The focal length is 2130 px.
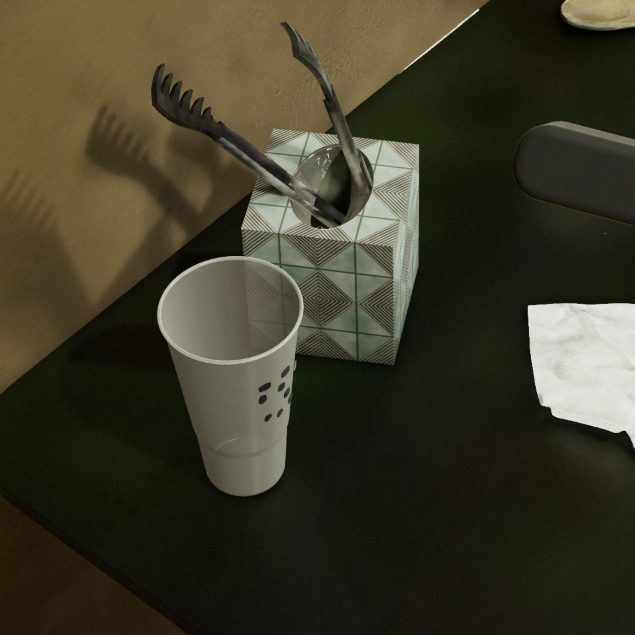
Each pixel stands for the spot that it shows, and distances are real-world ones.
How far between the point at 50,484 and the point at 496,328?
36.4cm

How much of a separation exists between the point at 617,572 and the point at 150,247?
460 mm

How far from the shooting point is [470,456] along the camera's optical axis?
5.138 feet

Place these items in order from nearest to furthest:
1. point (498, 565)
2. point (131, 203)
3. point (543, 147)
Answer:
point (543, 147) → point (498, 565) → point (131, 203)

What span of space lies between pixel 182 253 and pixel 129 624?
1.367 ft

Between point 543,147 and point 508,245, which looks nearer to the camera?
point 543,147

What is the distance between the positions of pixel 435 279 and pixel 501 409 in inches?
5.63

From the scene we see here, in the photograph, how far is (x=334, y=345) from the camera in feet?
5.33

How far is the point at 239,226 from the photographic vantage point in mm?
1738

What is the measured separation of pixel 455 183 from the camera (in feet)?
5.78

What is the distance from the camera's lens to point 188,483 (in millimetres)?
1559

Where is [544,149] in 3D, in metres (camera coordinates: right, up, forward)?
(0.088, 0.065, 0.828)

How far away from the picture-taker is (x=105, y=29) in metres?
1.51

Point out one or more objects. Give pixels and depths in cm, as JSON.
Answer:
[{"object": "tall plastic cup", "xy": [219, 368], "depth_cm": 141.5}]

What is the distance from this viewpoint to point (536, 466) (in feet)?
5.11

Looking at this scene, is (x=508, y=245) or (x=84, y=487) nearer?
(x=84, y=487)

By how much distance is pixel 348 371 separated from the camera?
162.7 centimetres

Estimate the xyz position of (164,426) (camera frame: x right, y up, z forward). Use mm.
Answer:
(-114, -82, 1596)
